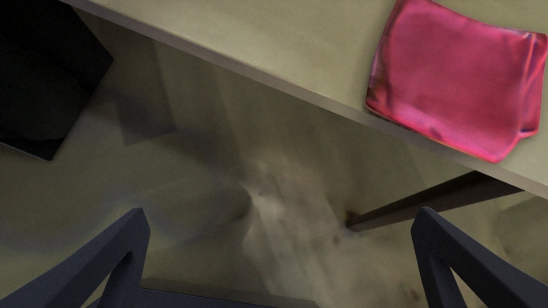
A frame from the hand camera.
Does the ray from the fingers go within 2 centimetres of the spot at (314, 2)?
no
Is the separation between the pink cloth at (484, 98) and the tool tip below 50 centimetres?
yes
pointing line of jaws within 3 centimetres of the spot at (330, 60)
no
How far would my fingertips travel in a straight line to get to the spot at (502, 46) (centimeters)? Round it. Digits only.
33
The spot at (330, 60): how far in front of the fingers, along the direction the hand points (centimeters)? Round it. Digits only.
24
